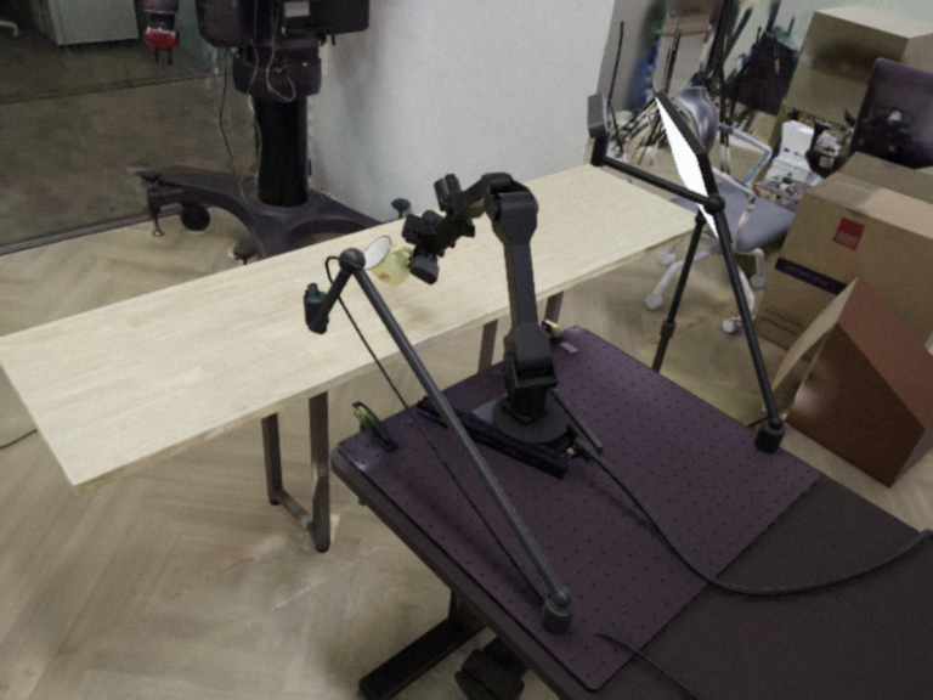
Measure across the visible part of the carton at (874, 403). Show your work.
True span: about 55.5 cm
Edges: (804, 330), (923, 455)
Span in the image = sqrt((923 - 804)^2 + (455 - 330)^2) = 173 px
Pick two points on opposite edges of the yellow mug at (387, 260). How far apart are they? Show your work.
True span: about 9.3 cm
Edges: (376, 278), (398, 245)
Span in the image = sqrt((398 - 376)^2 + (278 - 245)^2) = 40 px
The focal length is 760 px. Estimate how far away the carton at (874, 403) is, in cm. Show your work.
Distance from the camera = focal length * true span / span in the image = 760 * 55.5 / 173 = 243.8 cm
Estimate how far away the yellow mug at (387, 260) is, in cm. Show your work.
Distance from the camera = focal length * true span / span in the image = 760 * 9.3 / 40 = 176.7 cm
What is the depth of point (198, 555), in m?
2.034
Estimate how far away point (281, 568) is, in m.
2.028
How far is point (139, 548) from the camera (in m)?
2.036
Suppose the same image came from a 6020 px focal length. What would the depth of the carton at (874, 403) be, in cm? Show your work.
Distance from the camera = focal length * true span / span in the image = 6020 * 55.5 / 173 = 1931.3 cm
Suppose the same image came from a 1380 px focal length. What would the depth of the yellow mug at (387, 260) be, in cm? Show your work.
Distance from the camera = focal length * true span / span in the image = 1380 * 9.3 / 40 = 320.9 cm
